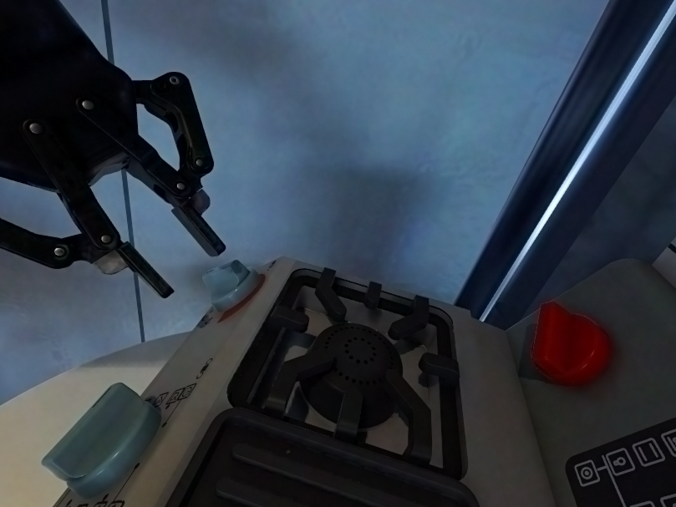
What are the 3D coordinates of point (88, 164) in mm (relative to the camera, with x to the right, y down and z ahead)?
(-126, -45, 175)

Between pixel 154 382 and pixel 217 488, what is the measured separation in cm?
9.8

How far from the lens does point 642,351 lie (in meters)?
0.17

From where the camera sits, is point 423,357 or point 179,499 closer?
point 179,499

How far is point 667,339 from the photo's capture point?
6.63 inches

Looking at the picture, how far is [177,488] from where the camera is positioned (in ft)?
0.44

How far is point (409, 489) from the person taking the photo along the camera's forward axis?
0.505 feet

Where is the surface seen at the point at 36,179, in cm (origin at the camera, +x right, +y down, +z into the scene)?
(-14.4, -3.5, 16.5)

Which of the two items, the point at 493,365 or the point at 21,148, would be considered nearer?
the point at 21,148

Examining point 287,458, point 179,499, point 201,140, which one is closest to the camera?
point 179,499

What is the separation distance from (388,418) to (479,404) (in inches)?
2.08

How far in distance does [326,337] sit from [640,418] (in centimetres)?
15.8

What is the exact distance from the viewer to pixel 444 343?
0.799 ft

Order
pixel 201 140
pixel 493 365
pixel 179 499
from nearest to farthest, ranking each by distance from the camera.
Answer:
pixel 179 499
pixel 201 140
pixel 493 365

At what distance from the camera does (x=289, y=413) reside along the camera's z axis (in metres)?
0.21

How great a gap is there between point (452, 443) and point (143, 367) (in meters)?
0.55

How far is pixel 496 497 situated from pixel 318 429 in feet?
0.28

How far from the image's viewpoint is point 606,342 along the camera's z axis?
0.618ft

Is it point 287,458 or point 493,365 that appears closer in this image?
point 287,458

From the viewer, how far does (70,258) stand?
0.555 ft

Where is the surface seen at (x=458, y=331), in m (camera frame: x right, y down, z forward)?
(0.085, 0.054, 0.248)

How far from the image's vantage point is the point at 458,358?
0.23m

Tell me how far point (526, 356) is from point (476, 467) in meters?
0.09
